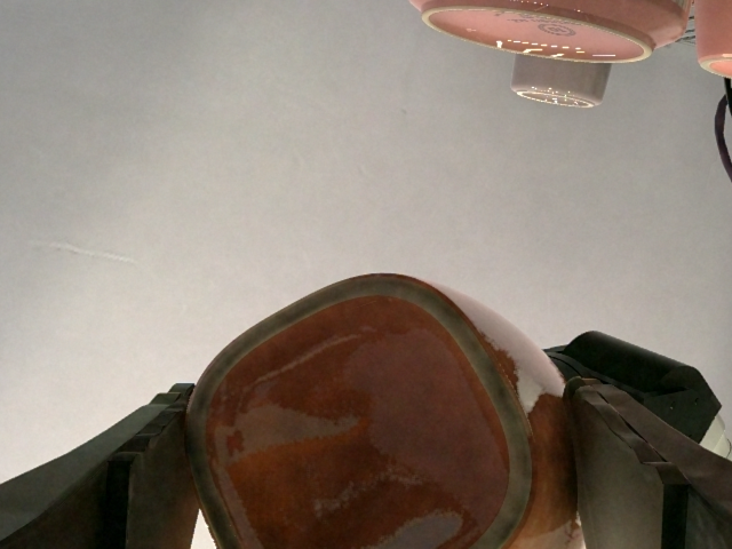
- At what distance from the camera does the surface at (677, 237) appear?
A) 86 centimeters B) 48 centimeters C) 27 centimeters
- A) 86 centimeters
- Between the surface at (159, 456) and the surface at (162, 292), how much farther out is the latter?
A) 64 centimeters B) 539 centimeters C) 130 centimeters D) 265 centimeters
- A) 64 centimeters
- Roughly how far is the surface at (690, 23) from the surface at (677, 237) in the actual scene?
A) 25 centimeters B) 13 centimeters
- A) 25 centimeters
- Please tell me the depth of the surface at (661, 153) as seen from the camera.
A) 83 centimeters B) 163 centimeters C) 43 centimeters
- A) 83 centimeters
